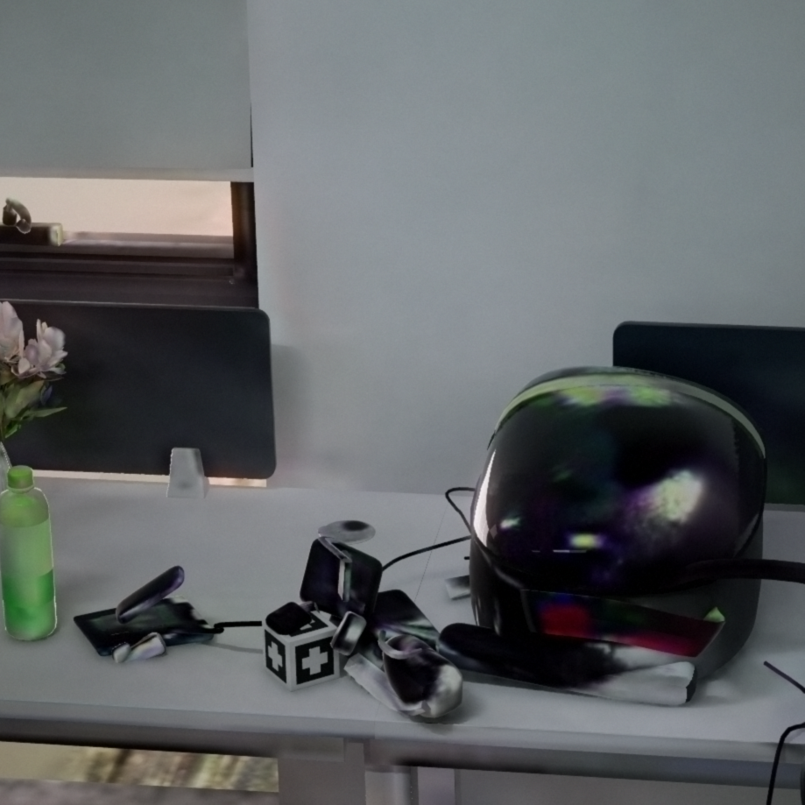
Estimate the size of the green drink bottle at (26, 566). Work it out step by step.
Actual span ≈ 18.7 cm
Opposite edges: (21, 488), (31, 639)
Span in pixels = √((31 − 21)² + (639 − 488)²) = 151 px
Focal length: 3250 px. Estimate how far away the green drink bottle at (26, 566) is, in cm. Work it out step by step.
Distance = focal length × actual span ÷ span in pixels = 3250 × 18.7 ÷ 151 = 402.5 cm
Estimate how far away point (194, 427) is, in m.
4.199
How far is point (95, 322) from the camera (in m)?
4.165
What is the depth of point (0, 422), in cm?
406.4
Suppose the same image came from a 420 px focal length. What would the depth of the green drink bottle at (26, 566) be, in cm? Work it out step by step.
Distance = focal length × actual span ÷ span in pixels = 420 × 18.7 ÷ 151 = 52.0 cm
